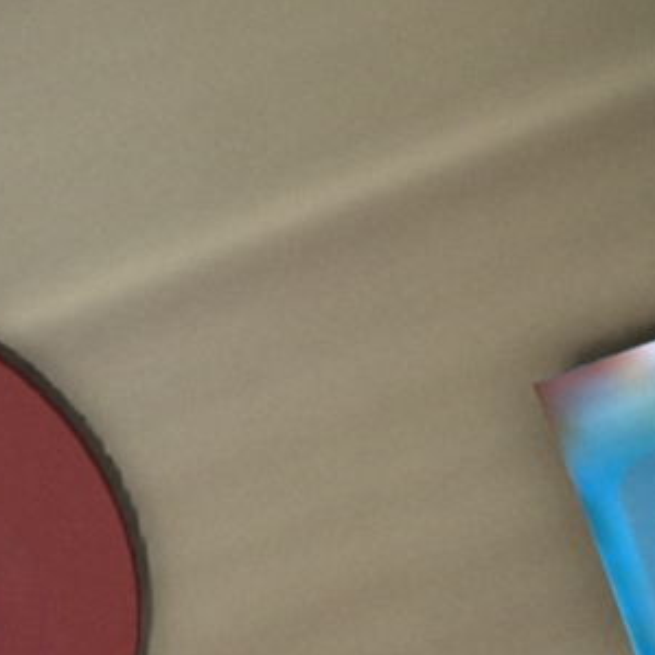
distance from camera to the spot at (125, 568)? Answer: Approx. 23.7 cm
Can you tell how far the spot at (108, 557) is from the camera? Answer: Approx. 23.7 cm
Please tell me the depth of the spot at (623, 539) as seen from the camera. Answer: Approx. 21.1 cm
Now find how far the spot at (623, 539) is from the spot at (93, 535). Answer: Approx. 7.7 cm
